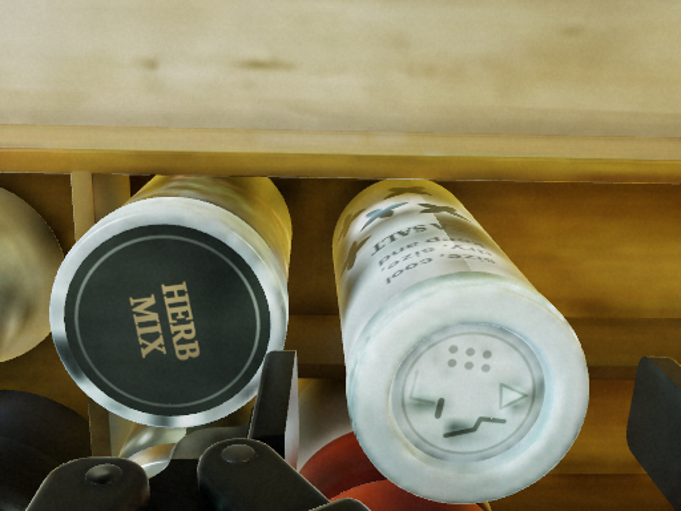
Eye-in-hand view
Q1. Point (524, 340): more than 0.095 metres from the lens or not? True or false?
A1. true

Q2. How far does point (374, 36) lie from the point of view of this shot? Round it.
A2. 0.25 metres

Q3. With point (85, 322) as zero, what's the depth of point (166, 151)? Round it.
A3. 0.03 metres

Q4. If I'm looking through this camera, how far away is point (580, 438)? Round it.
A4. 0.29 metres

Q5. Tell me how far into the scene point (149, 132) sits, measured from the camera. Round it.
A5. 0.24 metres

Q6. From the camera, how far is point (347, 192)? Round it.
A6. 0.26 metres

